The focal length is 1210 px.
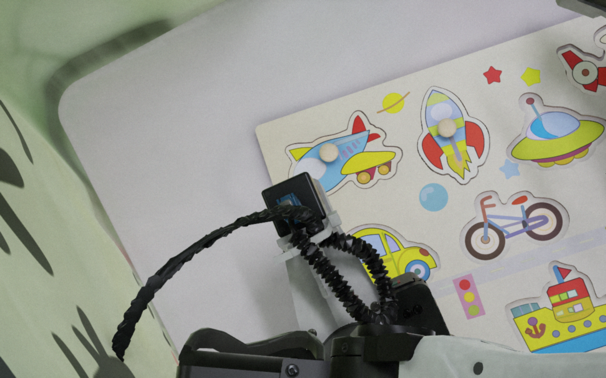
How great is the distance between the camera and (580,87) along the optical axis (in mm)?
794

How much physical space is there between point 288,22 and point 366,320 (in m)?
0.284

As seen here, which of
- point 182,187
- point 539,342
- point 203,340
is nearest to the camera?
point 203,340

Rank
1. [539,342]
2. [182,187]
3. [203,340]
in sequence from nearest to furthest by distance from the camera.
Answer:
[203,340], [539,342], [182,187]

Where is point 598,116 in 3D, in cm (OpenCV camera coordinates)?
(19.3, -4.7, 78.9)

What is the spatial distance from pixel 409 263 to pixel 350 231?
0.045 metres

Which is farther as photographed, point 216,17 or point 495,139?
point 216,17

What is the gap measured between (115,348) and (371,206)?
269 millimetres

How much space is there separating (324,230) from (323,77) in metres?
0.212

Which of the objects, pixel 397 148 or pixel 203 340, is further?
pixel 397 148

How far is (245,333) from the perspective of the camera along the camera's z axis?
796mm

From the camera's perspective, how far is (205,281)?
2.650 ft

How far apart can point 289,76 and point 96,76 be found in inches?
5.42

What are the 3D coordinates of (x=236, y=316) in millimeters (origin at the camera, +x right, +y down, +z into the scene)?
(-44, 85, 799)

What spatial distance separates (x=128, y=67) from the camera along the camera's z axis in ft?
2.788

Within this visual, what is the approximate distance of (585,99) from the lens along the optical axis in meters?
0.793

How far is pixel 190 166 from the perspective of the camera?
0.827 metres

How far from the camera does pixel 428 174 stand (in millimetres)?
796

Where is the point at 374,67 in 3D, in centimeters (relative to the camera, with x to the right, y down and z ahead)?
(4.9, -8.3, 82.4)

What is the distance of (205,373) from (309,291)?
128mm

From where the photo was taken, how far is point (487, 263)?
0.781 metres

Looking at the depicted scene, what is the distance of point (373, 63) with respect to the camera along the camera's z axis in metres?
0.825

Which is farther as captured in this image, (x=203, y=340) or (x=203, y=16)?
(x=203, y=16)
